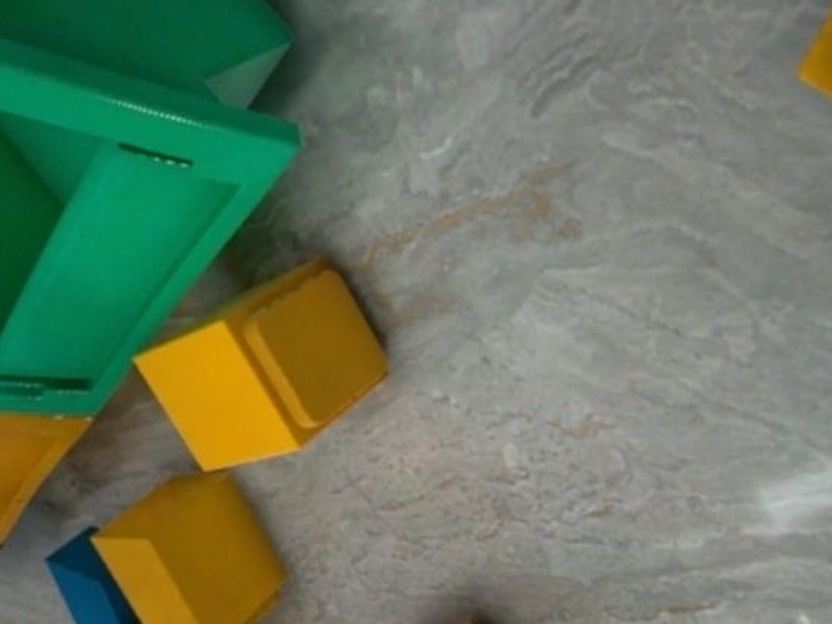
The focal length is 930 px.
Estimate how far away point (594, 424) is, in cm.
19.2
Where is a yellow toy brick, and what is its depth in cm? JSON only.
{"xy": [289, 365], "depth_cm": 19.1}
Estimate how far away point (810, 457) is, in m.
0.168
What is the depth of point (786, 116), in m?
0.142
